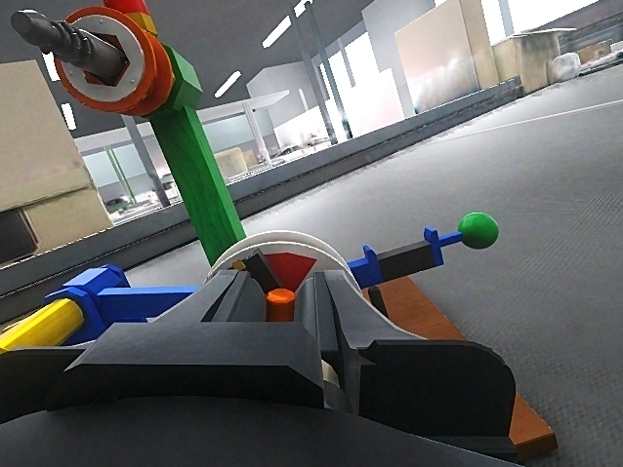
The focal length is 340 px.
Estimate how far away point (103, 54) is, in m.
0.10
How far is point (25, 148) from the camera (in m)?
0.59
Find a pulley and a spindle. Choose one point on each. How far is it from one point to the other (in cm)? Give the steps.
Pulley: pixel (135, 90), depth: about 11.4 cm
Spindle: pixel (69, 41), depth: about 8.9 cm
Offset in the image plane: about 0.6 cm
Depth offset = 11.4 - 8.9 = 2.5 cm
Total distance = sqrt(offset in the image plane^2 + depth offset^2) = sqrt(0.6^2 + 2.5^2) = 2.6 cm
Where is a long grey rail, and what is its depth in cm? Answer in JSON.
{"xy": [73, 257], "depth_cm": 58.6}
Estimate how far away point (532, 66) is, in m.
1.45
